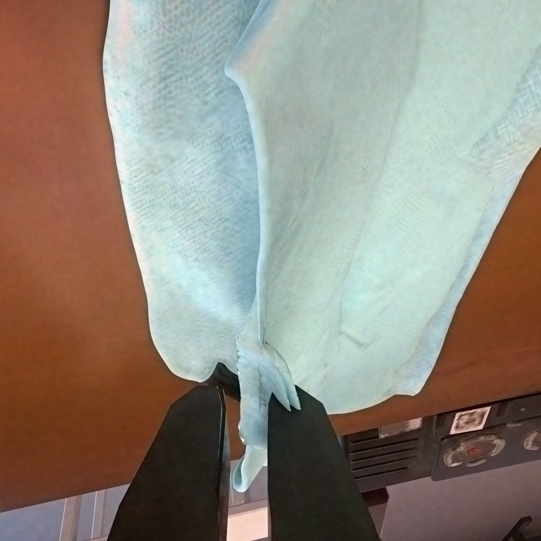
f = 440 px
[request] Estimate the real-world distance between the spot at (x=206, y=412) and the spot at (x=471, y=26). Round it. Say it as you would aloud.
[reply] eleven centimetres
[request] The spot at (x=109, y=433) or the spot at (x=206, y=412): which one is farther away from the camera?
[reply] the spot at (x=109, y=433)
[request] Hey, which is nearer the camera, the spot at (x=508, y=319) or the spot at (x=471, y=26)?
[reply] the spot at (x=471, y=26)
[request] Who's closer to the camera, the spot at (x=528, y=35) or the spot at (x=415, y=197)?
[reply] the spot at (x=528, y=35)
[request] How far is the spot at (x=65, y=198) from where the picture was taken? Round it. Say it as you would aloud.
[reply] fourteen centimetres
[request] How far is the spot at (x=528, y=35) located from the spot at (x=65, y=198)? Round it. Say it as you would aloud.
[reply] fourteen centimetres
